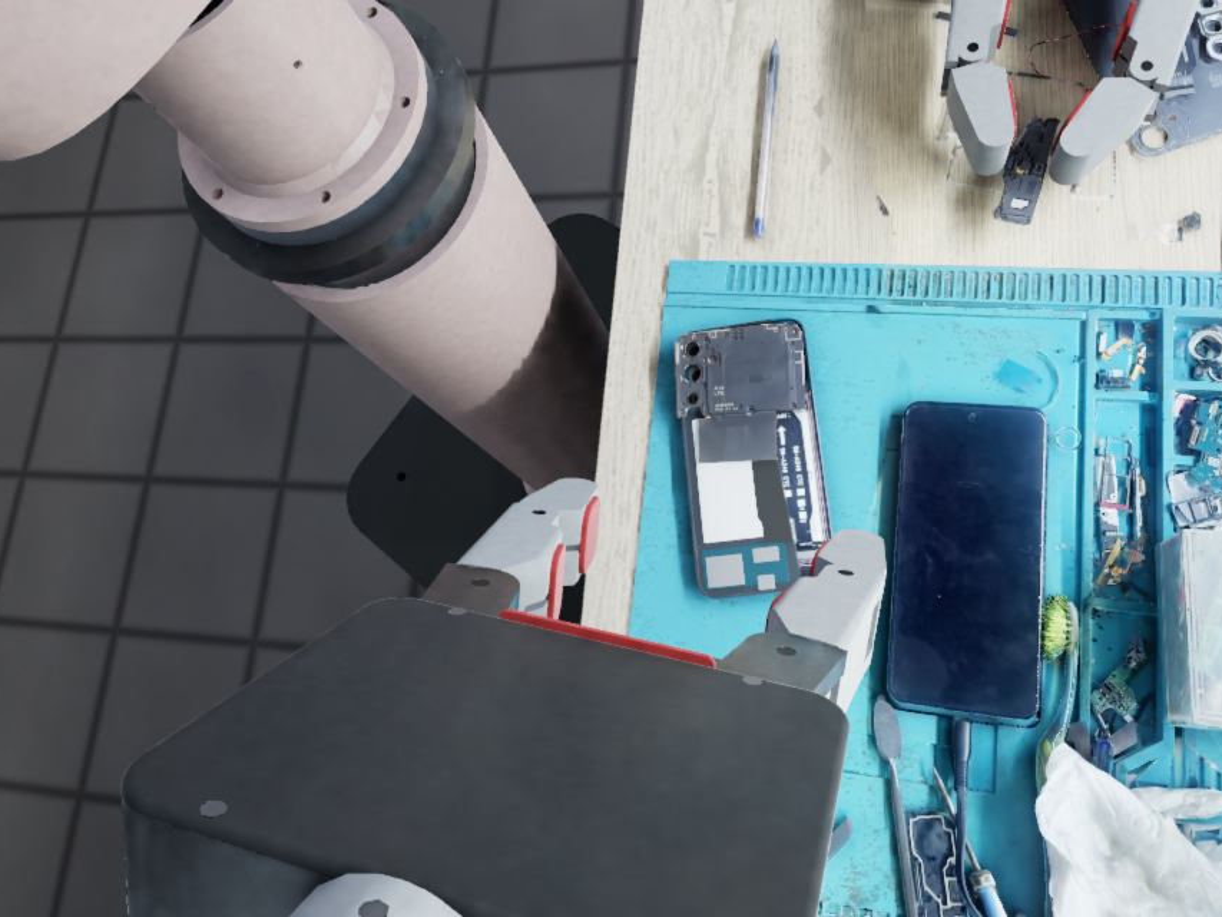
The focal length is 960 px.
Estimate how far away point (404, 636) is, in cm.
27.0
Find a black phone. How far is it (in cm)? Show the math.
Position in the image: (947, 661)
Opposite edges: (961, 712), (978, 404)
Size in pixels = √((978 - 961)² + (712 - 404)²) = 308 px
Physical size ≈ 16.0 cm
Depth = focal length × physical size / size in pixels = 960 × 16.0 / 308 = 49.9 cm
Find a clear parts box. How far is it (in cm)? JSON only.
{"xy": [1174, 682], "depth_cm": 44.4}
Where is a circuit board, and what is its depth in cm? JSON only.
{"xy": [1218, 464], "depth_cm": 47.9}
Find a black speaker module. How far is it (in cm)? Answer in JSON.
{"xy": [1025, 156], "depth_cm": 53.7}
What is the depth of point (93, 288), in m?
1.684
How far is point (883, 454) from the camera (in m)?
0.531
